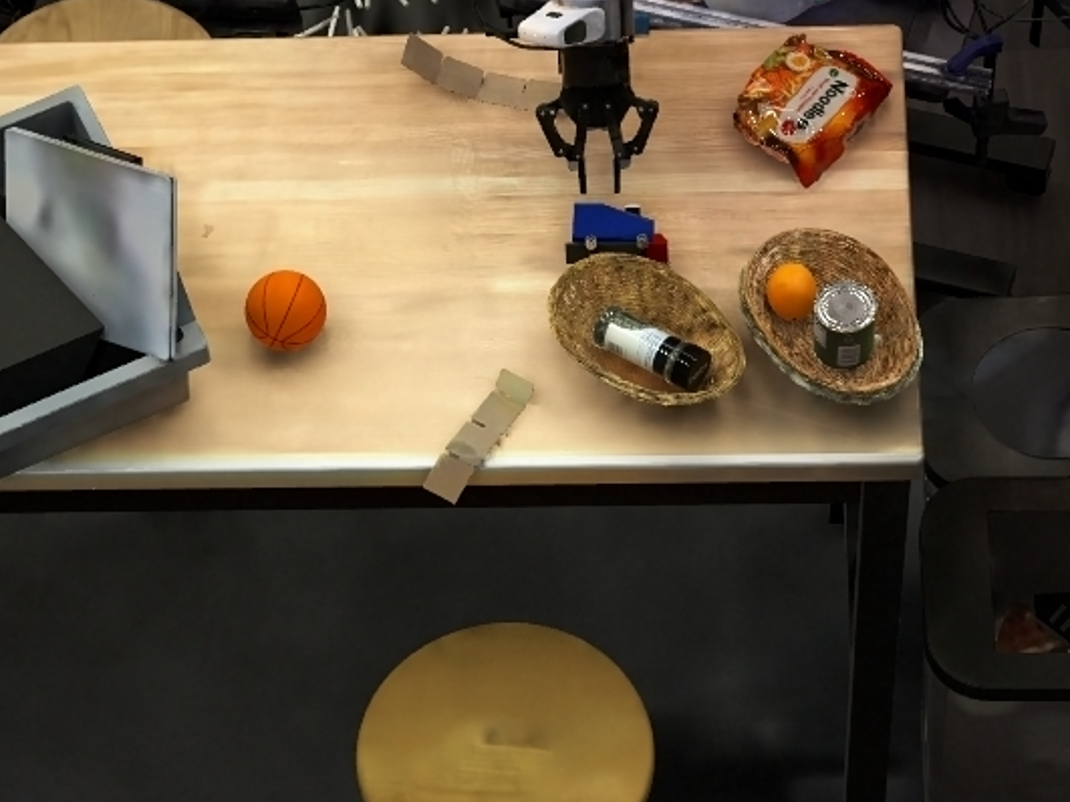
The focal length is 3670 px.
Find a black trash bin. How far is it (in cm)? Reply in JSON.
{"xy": [970, 593], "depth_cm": 430.5}
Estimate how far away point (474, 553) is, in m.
5.041
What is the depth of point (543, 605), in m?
4.987
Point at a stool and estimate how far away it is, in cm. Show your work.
Pixel: (484, 756)
Opposite edges: (356, 773), (652, 773)
Size in pixels = 652 - 356 = 296 px
Physical size ≈ 32.9 cm
Distance from the camera = focal length × physical size / size in pixels = 3670 × 32.9 / 296 = 407.9 cm
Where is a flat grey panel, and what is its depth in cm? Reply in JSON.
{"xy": [127, 206], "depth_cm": 386.0}
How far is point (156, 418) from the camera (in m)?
3.985
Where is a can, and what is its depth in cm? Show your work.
Pixel: (851, 339)
Opposite edges: (843, 372), (847, 280)
Size in pixels = √((847 - 843)² + (372 - 280)²) = 92 px
Physical size ≈ 9.9 cm
Distance from the camera = focal length × physical size / size in pixels = 3670 × 9.9 / 92 = 394.9 cm
